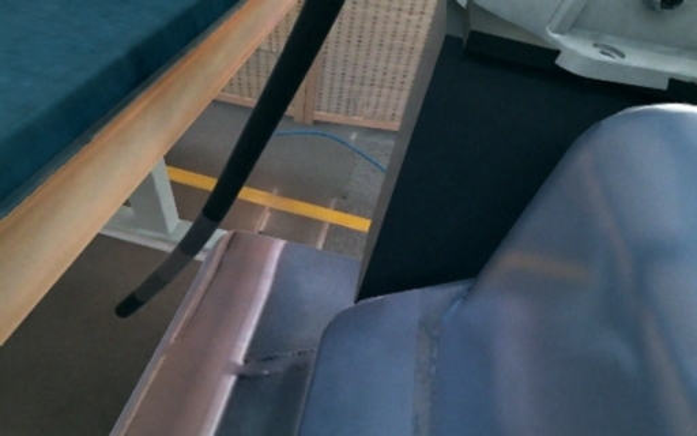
[INFO] pixel column 153, row 278 rearward offset from pixel column 298, row 49: 4.3 in.
[INFO] lens-to-pixel column 390, row 93 distance: 51.3 in.
[INFO] distance from pixel column 688, row 203 to pixel column 298, row 49: 5.2 in.
[INFO] pixel column 688, row 203 or pixel column 326, row 102 farther away: Pixel column 326, row 102.
[INFO] pixel column 339, row 34 depth: 45.7 in.
[INFO] estimated depth of pixel column 674, row 187: 4.0 in.
